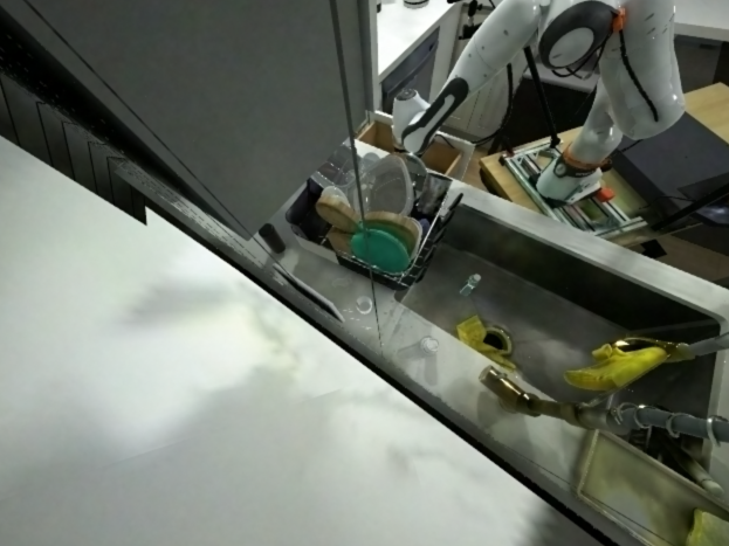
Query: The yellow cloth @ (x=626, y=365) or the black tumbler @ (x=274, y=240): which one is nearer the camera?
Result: The yellow cloth
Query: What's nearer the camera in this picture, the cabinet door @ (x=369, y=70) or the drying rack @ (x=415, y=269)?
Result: The cabinet door
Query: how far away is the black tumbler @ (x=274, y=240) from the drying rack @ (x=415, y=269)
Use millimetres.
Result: 422 mm
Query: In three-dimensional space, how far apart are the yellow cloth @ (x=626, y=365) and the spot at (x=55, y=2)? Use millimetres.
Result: 700 mm
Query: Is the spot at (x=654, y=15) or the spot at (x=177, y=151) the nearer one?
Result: The spot at (x=177, y=151)
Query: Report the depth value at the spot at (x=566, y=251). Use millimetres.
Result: 668 mm
